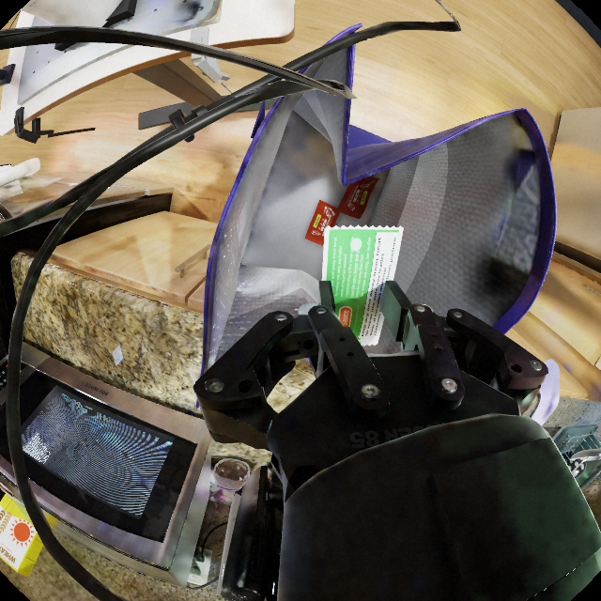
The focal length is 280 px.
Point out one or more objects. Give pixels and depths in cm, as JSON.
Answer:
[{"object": "dish rack", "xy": [577, 430], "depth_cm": 52.8}, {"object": "red packet", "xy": [321, 220], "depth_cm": 49.6}, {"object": "red chili sachet", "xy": [354, 202], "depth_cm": 48.3}]

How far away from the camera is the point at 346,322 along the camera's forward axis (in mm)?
180

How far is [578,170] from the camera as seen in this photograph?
70.6 centimetres

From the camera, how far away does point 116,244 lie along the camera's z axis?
1.962 ft

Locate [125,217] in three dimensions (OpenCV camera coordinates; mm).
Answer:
(-590, -280, 782)

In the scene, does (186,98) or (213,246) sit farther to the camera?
(186,98)

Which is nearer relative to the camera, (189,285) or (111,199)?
(189,285)

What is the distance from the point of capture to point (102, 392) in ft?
1.27

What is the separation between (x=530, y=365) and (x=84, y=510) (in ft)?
1.52

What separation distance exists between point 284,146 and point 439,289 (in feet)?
1.19

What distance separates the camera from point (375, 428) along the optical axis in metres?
0.07

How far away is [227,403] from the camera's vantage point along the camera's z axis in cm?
8.0

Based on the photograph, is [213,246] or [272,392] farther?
[272,392]

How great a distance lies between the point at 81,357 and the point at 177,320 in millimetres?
268

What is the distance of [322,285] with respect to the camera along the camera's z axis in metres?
0.16

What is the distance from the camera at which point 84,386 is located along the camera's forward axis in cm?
38.1

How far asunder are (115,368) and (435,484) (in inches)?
21.56

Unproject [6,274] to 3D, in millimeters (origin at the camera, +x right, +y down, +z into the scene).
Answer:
(-607, -53, 340)
